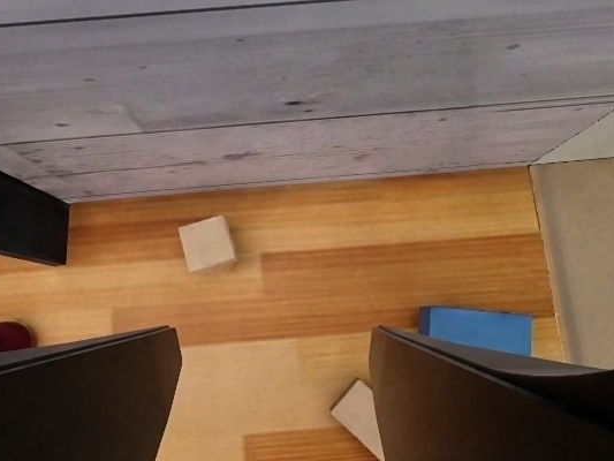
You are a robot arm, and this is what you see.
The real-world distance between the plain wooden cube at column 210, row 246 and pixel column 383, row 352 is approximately 21.7 cm.
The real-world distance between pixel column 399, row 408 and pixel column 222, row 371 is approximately 26.3 cm.
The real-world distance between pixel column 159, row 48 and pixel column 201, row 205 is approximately 19.1 cm.
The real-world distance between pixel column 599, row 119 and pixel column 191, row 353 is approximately 28.2 cm.
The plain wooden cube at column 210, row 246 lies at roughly 29.6 cm from the camera.
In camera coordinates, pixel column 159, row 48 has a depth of 15.9 cm.
